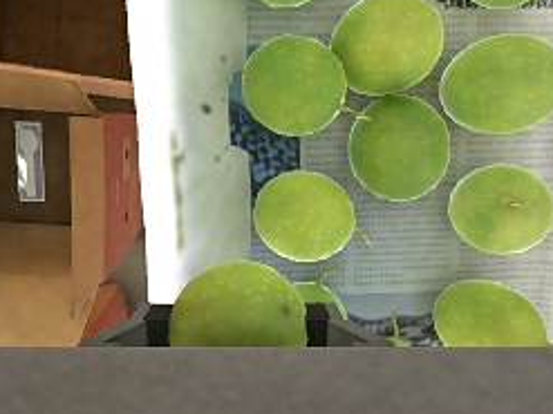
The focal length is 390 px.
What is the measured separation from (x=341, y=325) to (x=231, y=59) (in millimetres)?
158

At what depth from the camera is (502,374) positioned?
10.4 cm

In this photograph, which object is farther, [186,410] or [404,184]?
[404,184]

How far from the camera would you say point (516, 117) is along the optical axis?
0.710ft

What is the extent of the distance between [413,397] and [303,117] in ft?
0.46

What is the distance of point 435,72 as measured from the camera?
252mm

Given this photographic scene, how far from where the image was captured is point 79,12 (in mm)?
508

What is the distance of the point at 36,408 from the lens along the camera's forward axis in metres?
0.08

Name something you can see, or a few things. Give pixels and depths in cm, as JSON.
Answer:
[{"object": "round green fruit", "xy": [493, 220], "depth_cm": 22.4}]

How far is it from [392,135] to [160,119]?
119mm

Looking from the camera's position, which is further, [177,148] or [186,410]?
[177,148]

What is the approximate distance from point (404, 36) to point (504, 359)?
14.9 cm

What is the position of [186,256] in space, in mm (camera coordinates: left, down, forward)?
(50, 26, 207)

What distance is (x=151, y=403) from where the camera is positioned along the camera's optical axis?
8.6 centimetres

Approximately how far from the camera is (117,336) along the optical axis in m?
0.13

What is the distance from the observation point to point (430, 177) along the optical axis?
21.6 centimetres

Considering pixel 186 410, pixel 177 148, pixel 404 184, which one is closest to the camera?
pixel 186 410

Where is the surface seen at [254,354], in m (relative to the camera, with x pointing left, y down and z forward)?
(0.007, 0.040, 0.106)
